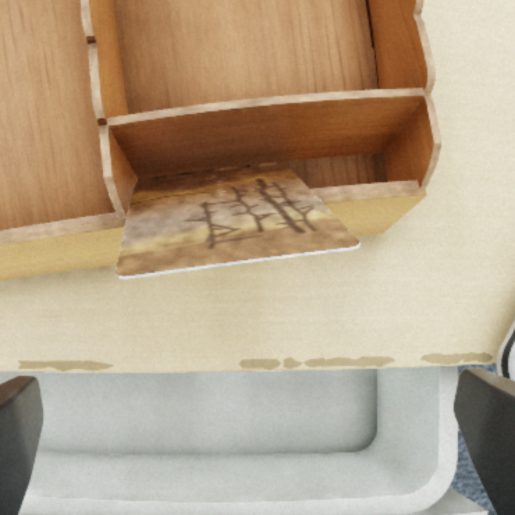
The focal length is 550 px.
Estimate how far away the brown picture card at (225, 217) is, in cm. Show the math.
Physical size ≈ 5.4 cm
Endpoints: (124, 231), (325, 204)
Size in the image = √((325 − 124)² + (231 − 204)²) = 203 px
Distance = focal length × physical size / size in the image = 550 × 5.4 / 203 = 14.6 cm
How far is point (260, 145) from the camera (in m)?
0.173
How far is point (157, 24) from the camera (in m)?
0.175
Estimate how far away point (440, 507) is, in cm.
23.6
